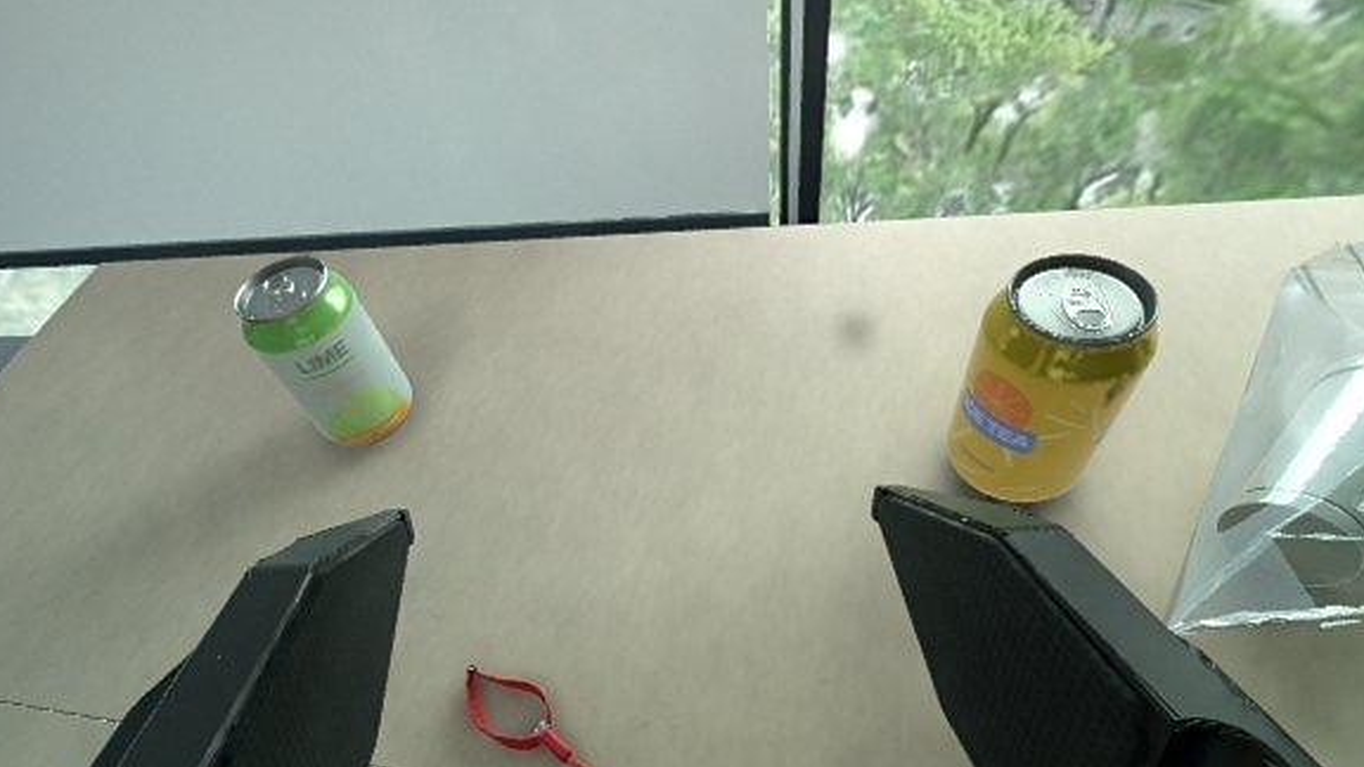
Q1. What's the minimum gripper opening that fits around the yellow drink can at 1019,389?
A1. Looks like 6.7 cm.

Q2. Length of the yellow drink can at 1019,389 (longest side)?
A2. around 11.7 cm

